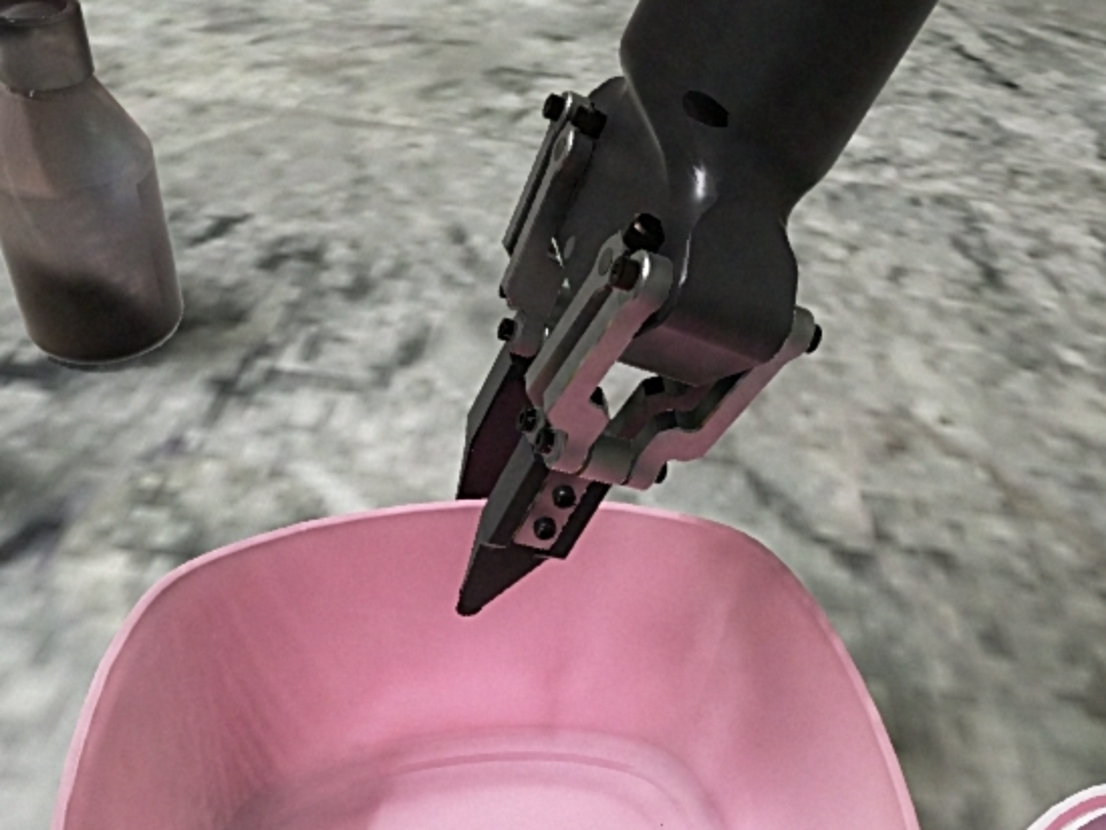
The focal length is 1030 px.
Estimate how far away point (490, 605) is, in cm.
28.9
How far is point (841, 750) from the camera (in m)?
0.242
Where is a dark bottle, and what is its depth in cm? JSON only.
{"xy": [107, 238], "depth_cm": 40.7}
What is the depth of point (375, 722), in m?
0.307
